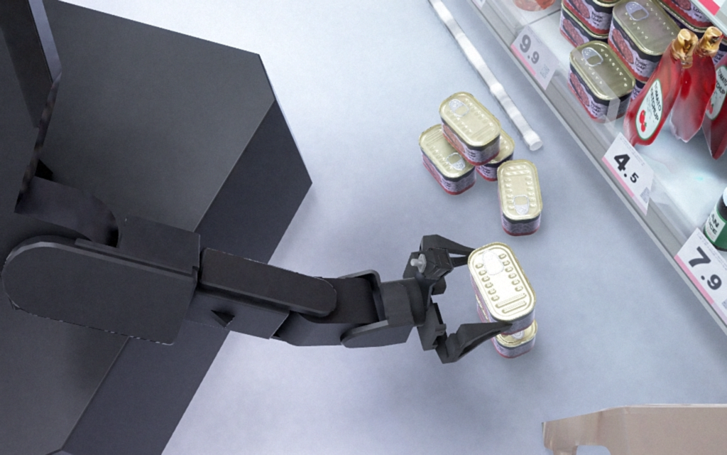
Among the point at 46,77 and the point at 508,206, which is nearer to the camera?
the point at 46,77

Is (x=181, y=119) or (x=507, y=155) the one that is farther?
(x=507, y=155)

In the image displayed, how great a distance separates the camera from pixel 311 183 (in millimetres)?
1099

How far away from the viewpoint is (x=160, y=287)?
667mm

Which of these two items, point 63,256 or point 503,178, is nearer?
point 63,256

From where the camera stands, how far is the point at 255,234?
985 millimetres

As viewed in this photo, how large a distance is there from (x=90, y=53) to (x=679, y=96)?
2.615ft

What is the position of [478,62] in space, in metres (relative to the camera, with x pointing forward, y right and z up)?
(1.183, 0.191, 0.274)

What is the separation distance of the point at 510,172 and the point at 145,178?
510 millimetres

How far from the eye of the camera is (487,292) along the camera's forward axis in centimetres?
83.2

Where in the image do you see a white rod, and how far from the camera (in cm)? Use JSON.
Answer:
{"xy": [529, 138], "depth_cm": 109.6}

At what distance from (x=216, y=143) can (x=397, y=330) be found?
336 millimetres

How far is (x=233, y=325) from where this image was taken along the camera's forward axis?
2.475 feet

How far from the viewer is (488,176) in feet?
3.557

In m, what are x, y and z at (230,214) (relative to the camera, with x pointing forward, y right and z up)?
(0.907, -0.170, 0.017)

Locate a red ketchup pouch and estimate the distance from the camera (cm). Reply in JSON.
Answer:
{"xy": [662, 84], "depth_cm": 82.3}

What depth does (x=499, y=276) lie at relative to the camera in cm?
83.9

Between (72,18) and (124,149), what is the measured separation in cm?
28.1

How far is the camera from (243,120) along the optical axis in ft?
2.998
